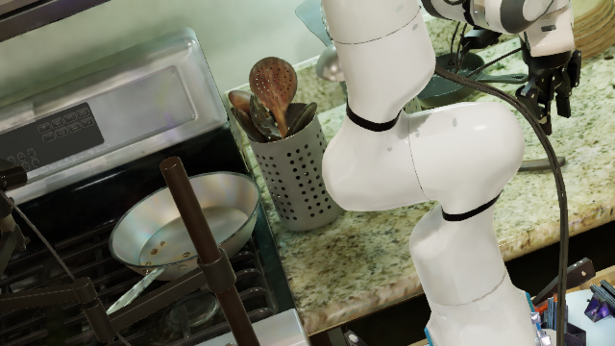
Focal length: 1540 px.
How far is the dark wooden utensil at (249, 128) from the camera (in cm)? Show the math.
Real size ≈ 7.0 cm
Opposite edges: (234, 107), (260, 142)
Size in the image = sqrt((260 - 234)^2 + (142 - 107)^2) = 44 px
Distance = focal length * real size / size in the image = 1540 * 7.0 / 44 = 245.0 cm
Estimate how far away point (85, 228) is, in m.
2.755
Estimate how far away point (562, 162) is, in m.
2.444
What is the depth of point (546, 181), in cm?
243.3
